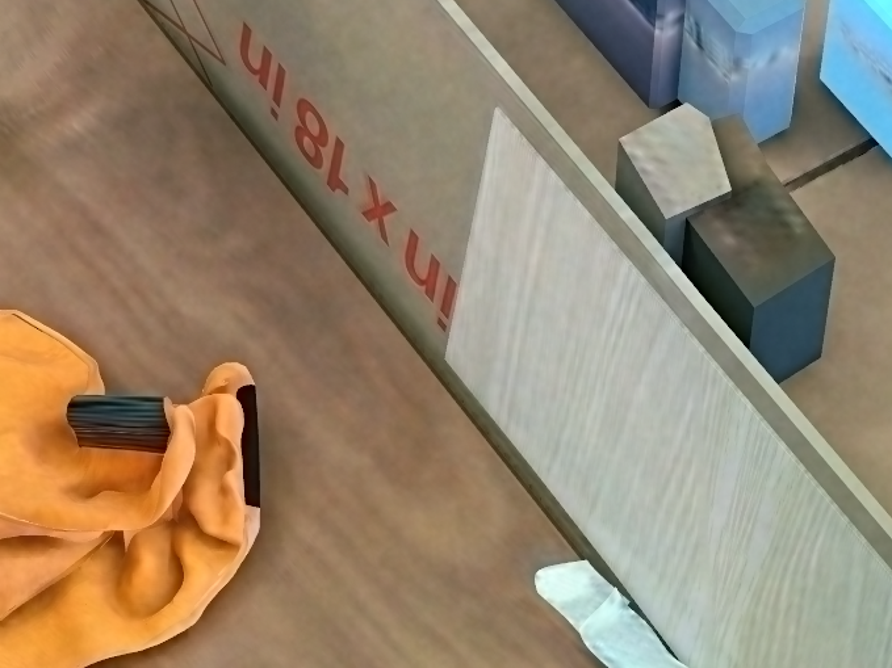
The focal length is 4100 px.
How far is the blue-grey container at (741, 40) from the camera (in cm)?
147.2
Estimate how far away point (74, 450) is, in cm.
148.7
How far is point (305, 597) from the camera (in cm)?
145.8
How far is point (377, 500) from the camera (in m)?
1.483
